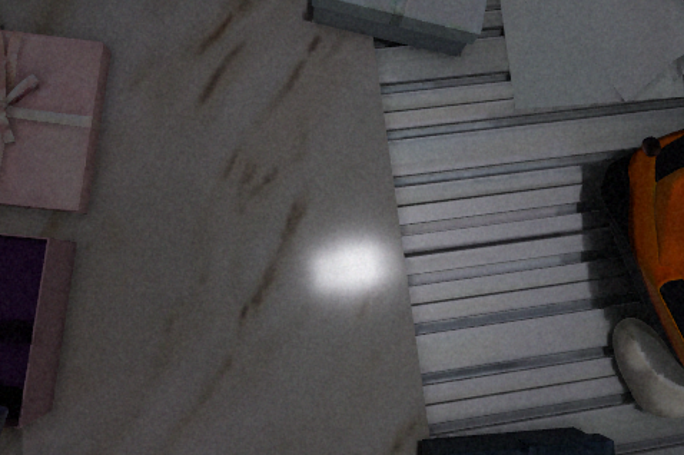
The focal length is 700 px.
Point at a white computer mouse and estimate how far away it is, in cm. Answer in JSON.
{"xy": [650, 356], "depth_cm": 61.5}
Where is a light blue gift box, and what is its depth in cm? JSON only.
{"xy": [378, 27], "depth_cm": 64.0}
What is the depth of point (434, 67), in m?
0.672
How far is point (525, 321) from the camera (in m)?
0.649
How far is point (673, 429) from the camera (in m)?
0.649
